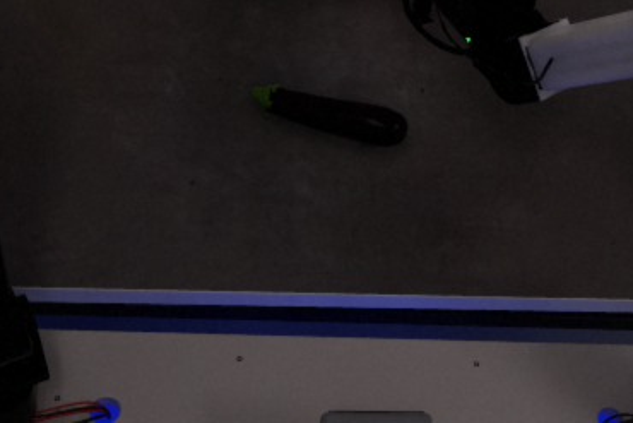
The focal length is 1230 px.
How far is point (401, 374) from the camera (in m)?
1.135
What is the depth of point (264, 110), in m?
1.294
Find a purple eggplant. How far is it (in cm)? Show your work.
Position in the image: (313, 110)
Edge pixels: (258, 101), (408, 131)
Span in pixels = √((408 − 258)² + (131 − 101)²) = 153 px
Real span ≈ 15.9 cm
Distance from the camera = focal length × real span / span in pixels = 1230 × 15.9 / 153 = 127.8 cm
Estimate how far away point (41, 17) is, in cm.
130.5
